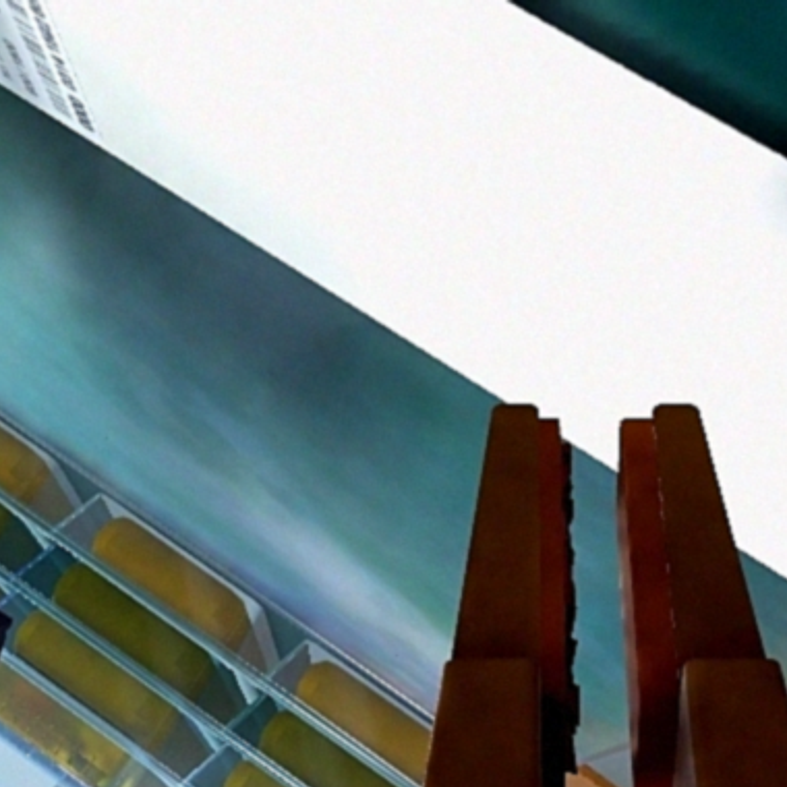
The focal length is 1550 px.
Please check if the fingers are aligned to the white label sheet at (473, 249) within 4 cm. Answer: Yes.
teleop check: sideways distance from claw to the tray at (237, 609) in cm? Answer: left 10.8
Check whether the end effector's approach axis comes within 4.6 cm of the white label at (15, 54). Answer: No.
Check whether the end effector's approach axis comes within 3 cm of the spot at pixel (216, 63). Answer: No.
gripper axis vs the spot at pixel (487, 386): inside 2 cm? Answer: No.
